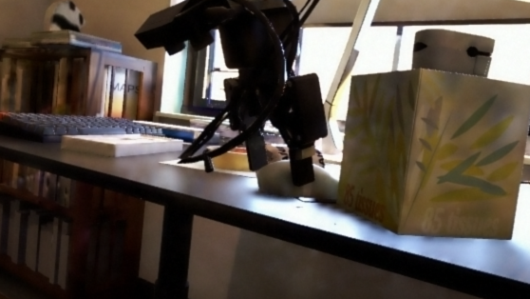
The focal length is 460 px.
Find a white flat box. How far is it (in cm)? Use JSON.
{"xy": [135, 148], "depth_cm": 67.2}
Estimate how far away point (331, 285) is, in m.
1.35
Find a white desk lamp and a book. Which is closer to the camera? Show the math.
White desk lamp: pixel (331, 147), depth ≈ 95.6 cm
Book: pixel (73, 45), depth ≈ 149.4 cm
Comparison: 95.6 < 149.4
Closer to the camera: white desk lamp
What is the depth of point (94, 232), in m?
1.72
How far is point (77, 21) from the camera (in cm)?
181.2
